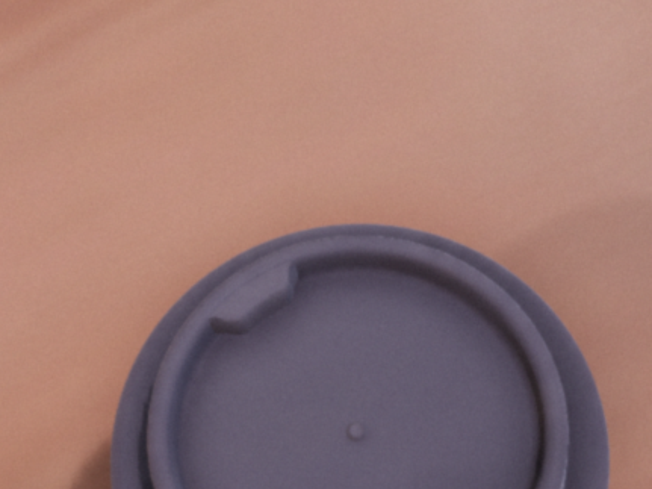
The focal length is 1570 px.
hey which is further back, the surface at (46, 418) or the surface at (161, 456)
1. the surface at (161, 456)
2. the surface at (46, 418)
2
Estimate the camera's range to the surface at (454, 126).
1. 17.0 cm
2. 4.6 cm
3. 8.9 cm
1
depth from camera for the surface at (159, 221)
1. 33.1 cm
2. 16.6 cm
2
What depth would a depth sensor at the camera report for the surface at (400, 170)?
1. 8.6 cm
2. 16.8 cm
2
